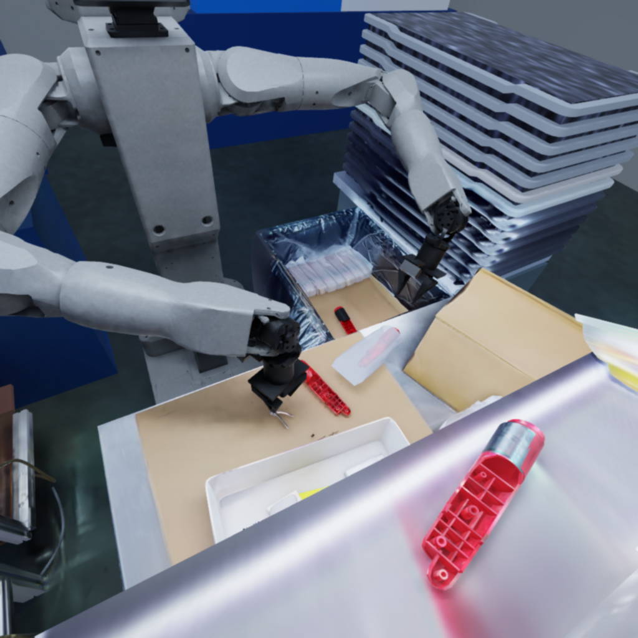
1. Depth of the white curved scrap at column 622, row 341 from the viewer?
A: 29.9 centimetres B: 47.1 centimetres
B
2. What is the true 3D distance from the flat tapered sleeve at column 368, row 356 to the white curved scrap at column 622, row 341?
A: 22.9 centimetres B: 49.1 centimetres
B
3. Need depth of the flat tapered sleeve at column 368, row 356 from the camera.
A: 62.0 centimetres B: 124.4 centimetres C: 87.9 centimetres D: 43.8 centimetres
C
4. how far between the spot at pixel column 372, row 293 and the spot at pixel column 496, row 143
A: 95.6 centimetres B: 31.8 centimetres C: 66.2 centimetres D: 45.9 centimetres
C
5. Find which of the spot at pixel column 169, row 158 and the spot at pixel column 536, row 258 lies farther from the camera.
A: the spot at pixel column 169, row 158 B: the spot at pixel column 536, row 258
B
6. Less than 200 centimetres from the camera: is that where the spot at pixel column 434, row 301 is?
A: No B: Yes
B
7. What is the direct line distance between the spot at pixel column 169, row 158 and the spot at pixel column 495, row 171?
A: 84.6 centimetres B: 163.9 centimetres
A
8. The spot at pixel column 495, row 171 or the spot at pixel column 372, row 293, which one's closer?
A: the spot at pixel column 495, row 171 B: the spot at pixel column 372, row 293
A
